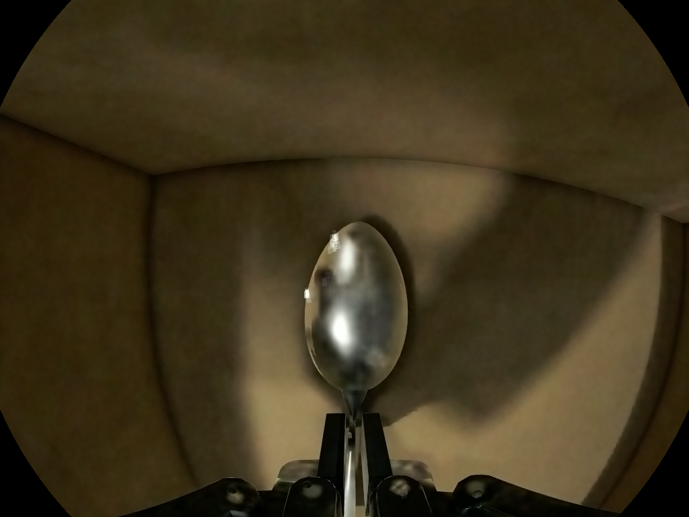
Question: distance from the steel spoon seen at (348, 338) to the spot at (454, 387), in centimetres?
Answer: 6.3

Question: between the steel spoon seen at (348, 338) and the spot at (163, 312) which is further from camera
Answer: spot at (163, 312)

Question: Let me check the distance from the spot at (375, 274) to the spot at (502, 211). Give it in centimetres.
Answer: 6.8

Question: Okay, the spot at (454, 387) versus the spot at (327, 117): which one's closer to the camera?
Answer: spot at (327, 117)

Question: What distance separates the spot at (327, 117) from the spot at (163, 312), in centimetres?
Answer: 11.1

Question: Along the viewing direction, how far away is the spot at (379, 165), in centimetres?
Answer: 10.0

Question: Checking: how far is the spot at (375, 274) from my camera right now, in centimetres?
Answer: 8.1

Question: Depth estimate for the spot at (502, 211), please. Give it in centimetres.
Answer: 9.9

